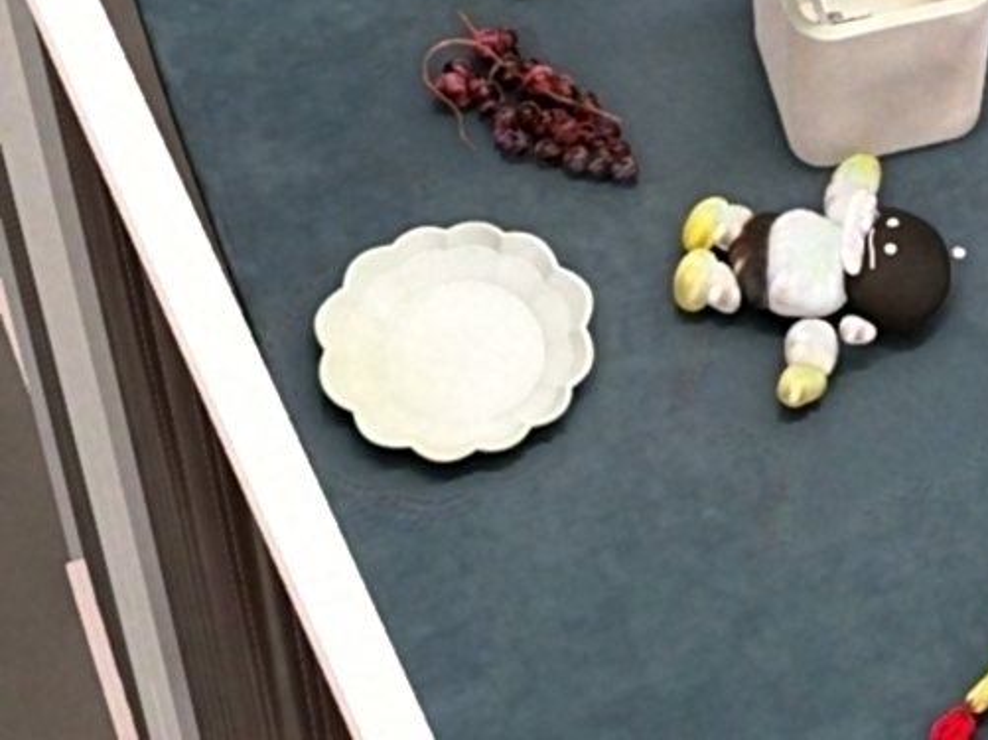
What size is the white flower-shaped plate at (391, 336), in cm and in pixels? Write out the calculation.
Actual span: about 16.3 cm
Edges: (323, 356), (585, 328)
Span in the image = sqrt((585 - 323)^2 + (356 - 328)^2) = 263 px
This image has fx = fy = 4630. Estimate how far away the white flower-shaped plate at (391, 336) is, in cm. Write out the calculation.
Distance = focal length * actual span / span in the image = 4630 * 16.3 / 263 = 287.0 cm
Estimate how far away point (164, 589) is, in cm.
246.7
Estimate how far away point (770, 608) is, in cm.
283.0
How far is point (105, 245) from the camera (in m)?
2.076
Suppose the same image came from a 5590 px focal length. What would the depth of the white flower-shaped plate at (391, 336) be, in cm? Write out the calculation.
Distance = focal length * actual span / span in the image = 5590 * 16.3 / 263 = 346.5 cm
